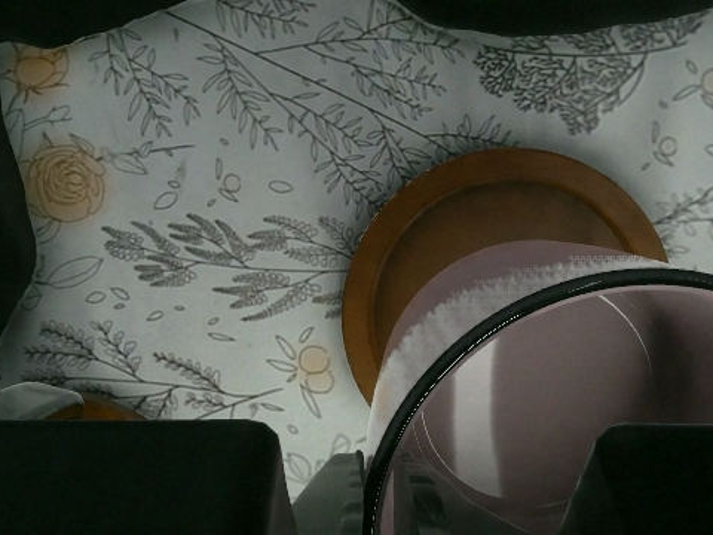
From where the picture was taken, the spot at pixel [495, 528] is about 0.088 meters away.
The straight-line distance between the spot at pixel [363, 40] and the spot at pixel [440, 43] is 0.026 meters.
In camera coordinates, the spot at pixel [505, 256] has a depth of 0.165 meters.
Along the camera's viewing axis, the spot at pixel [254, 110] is 0.259 meters out.
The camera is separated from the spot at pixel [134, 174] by 0.264 meters.
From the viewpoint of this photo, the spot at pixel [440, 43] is 0.255 meters away.
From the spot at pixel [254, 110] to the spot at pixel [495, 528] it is 0.197 meters.
